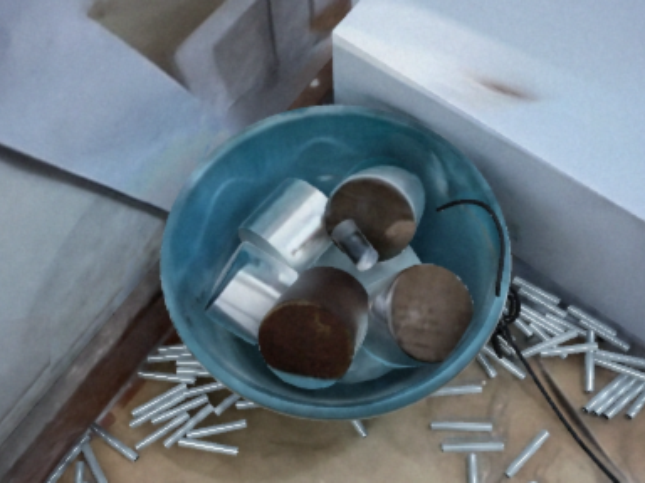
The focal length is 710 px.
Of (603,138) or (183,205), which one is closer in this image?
(603,138)

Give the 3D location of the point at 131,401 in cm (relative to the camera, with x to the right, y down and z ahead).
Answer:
(-10.1, 8.5, 37.7)

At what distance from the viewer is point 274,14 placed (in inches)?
17.79

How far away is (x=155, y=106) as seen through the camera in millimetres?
391

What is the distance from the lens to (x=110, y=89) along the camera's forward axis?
351 millimetres

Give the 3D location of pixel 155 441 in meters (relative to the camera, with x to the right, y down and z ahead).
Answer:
(-0.087, 0.104, 0.366)

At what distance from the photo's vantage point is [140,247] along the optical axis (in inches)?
17.78

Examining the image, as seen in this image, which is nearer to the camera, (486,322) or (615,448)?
(486,322)

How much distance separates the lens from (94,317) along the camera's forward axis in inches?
17.19

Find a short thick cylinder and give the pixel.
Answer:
(434, 296)

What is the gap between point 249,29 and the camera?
0.435 meters

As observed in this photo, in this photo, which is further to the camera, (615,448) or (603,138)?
(615,448)

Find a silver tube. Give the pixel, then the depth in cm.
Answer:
(477, 446), 35.6 cm

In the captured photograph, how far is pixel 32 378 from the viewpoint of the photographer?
0.401 metres

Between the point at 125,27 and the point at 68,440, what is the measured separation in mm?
205

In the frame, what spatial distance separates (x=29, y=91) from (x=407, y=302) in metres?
0.192

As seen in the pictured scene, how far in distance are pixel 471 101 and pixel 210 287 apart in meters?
0.159

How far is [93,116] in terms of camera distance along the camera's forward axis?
34.9cm

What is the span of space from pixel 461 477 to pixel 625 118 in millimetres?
191
